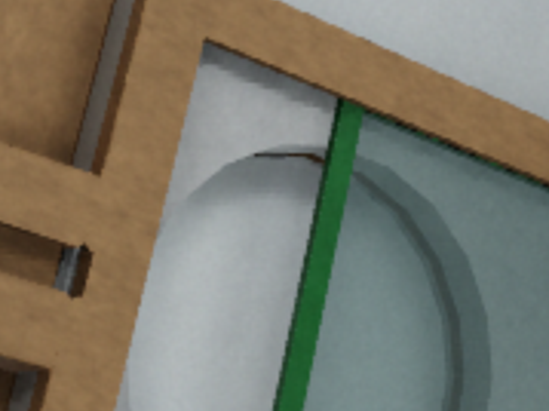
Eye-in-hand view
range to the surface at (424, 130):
34.6 centimeters
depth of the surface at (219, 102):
32.6 centimeters
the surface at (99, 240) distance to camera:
30.0 centimeters
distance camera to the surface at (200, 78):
32.4 centimeters
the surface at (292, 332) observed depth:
32.6 centimeters
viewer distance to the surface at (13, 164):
29.2 centimeters
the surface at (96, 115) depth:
31.5 centimeters
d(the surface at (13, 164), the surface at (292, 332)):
7.4 centimeters
